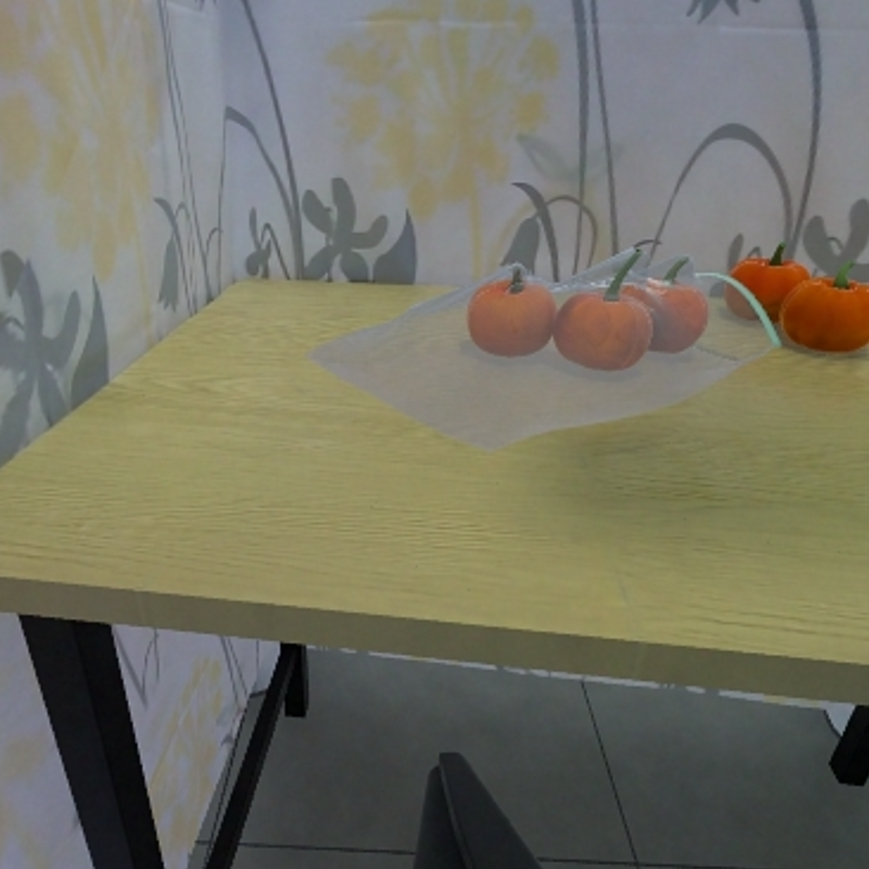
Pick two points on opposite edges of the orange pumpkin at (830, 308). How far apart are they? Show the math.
Actual span ≈ 7.8 cm
Opposite edges: (815, 277), (852, 351)
Span in pixels = sqrt((852 - 815)^2 + (351 - 277)^2) = 83 px
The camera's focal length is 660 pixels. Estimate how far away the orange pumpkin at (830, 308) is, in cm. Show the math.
Distance from the camera = focal length * actual span / span in pixels = 660 * 7.8 / 83 = 62.0 cm
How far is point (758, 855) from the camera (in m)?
0.928
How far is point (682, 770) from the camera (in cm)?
104.5
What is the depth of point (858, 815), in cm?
98.1
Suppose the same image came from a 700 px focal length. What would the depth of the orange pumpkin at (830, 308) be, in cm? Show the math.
Distance from the camera = focal length * actual span / span in pixels = 700 * 7.8 / 83 = 65.8 cm
